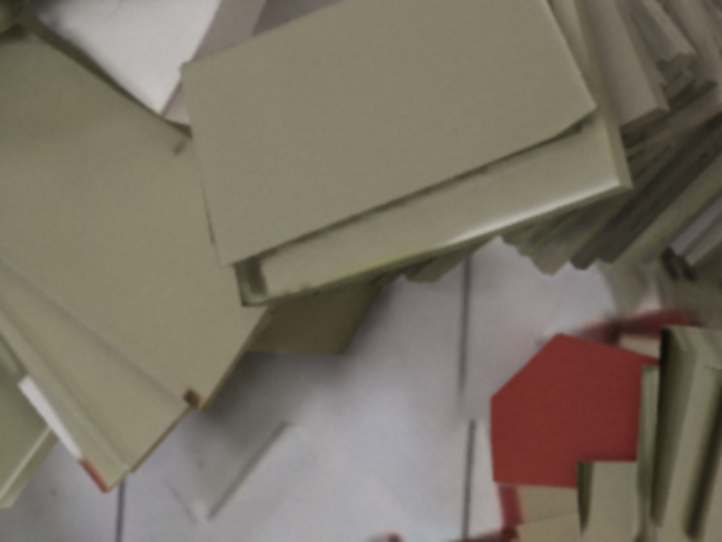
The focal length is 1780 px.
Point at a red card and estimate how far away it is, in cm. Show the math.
Pixel: (568, 380)
Opposite edges: (550, 486), (584, 339)
Size in the image = √((584 − 550)² + (486 − 339)²) = 151 px
Actual size ≈ 10.2 cm
Distance from the camera = focal length × actual size / size in the image = 1780 × 10.2 / 151 = 120.2 cm
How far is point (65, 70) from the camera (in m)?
1.155
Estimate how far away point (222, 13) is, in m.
1.082
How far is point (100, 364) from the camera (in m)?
1.098
